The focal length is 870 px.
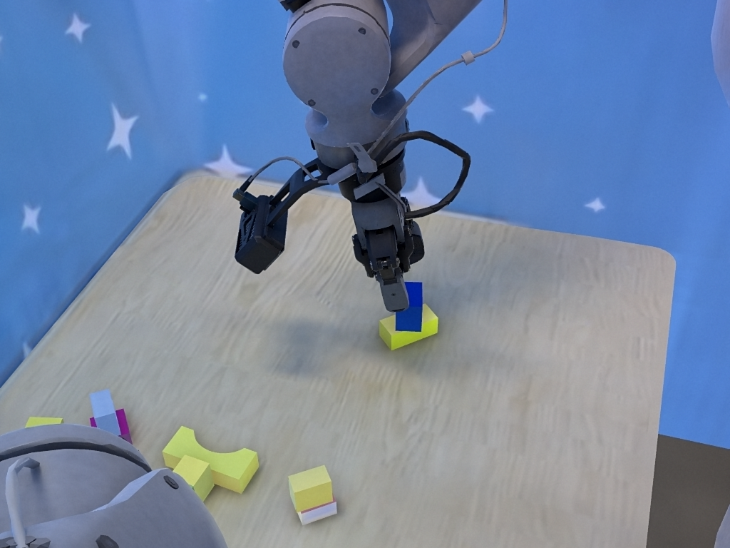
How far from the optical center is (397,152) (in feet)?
2.227

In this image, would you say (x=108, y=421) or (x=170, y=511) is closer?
(x=170, y=511)

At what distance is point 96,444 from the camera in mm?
277

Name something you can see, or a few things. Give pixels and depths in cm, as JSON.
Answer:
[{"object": "yellow arch block", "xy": [234, 474], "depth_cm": 71.2}, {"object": "light blue rectangular block", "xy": [105, 418], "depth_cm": 73.2}]

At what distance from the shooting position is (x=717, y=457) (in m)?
1.658

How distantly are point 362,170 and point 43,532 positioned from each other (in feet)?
1.556

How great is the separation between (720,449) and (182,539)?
163.7 cm

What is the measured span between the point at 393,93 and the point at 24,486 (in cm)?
49.0

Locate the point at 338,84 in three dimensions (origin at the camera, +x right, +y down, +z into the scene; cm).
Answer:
(-1.8, -13.3, 61.1)

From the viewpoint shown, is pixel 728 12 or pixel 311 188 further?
pixel 311 188

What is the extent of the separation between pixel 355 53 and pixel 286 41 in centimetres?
5.0

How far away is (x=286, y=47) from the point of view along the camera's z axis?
1.964 ft

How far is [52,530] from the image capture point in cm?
18.8

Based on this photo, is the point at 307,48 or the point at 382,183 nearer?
the point at 307,48

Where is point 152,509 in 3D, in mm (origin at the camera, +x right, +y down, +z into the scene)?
(-55, 62, 228)

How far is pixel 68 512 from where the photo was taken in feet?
0.817

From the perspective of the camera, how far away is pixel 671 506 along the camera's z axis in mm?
1574

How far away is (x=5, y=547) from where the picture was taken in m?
0.176
